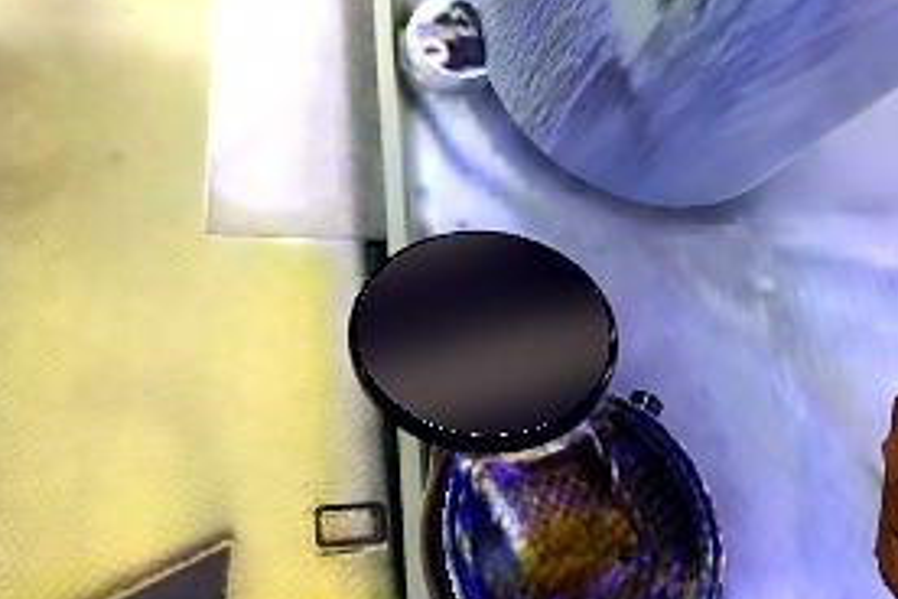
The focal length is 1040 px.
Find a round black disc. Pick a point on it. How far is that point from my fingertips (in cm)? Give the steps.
Where the fingertips would meet: at (369, 498), depth ≈ 6.2 cm
Round black disc: at (418, 343), depth ≈ 16.9 cm
Ahead = object depth - fingertip depth = 16.9 - 6.2 = 10.7 cm
Right of the fingertips ≈ 0.4 cm
Down from the fingertips ≈ 0.6 cm
Distance = √(ahead² + right² + down²) = √(10.7² + 0.4² + 0.6²) = 10.7 cm
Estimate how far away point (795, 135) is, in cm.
17.1
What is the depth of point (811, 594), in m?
0.179
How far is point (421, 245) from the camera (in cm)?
18.4
